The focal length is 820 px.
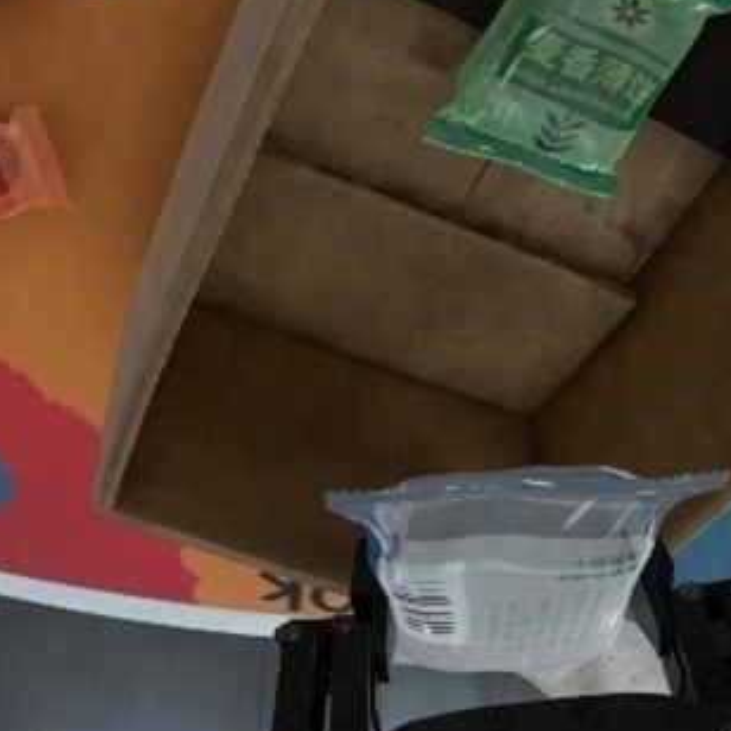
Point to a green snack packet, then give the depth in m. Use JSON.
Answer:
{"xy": [601, 53], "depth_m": 0.188}

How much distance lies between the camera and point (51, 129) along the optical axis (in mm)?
239

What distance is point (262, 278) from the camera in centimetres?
26.6

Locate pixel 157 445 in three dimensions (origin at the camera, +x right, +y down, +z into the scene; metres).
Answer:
(-0.060, 0.024, 0.231)

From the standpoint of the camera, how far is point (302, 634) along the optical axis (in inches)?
6.12

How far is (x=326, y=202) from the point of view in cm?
24.0

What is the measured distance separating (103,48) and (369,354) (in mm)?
138

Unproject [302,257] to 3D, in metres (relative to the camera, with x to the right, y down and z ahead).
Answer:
(-0.020, -0.034, 0.257)

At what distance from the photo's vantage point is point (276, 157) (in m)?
0.230

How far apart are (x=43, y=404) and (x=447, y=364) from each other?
17.3 cm

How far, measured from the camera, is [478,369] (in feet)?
0.959

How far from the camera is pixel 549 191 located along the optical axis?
0.243 meters

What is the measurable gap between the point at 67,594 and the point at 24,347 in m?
0.218

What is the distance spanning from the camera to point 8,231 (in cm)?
26.9

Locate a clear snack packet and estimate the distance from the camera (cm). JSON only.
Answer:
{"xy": [566, 589], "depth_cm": 14.9}

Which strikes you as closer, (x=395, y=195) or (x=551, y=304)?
(x=395, y=195)

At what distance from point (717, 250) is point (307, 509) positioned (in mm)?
145
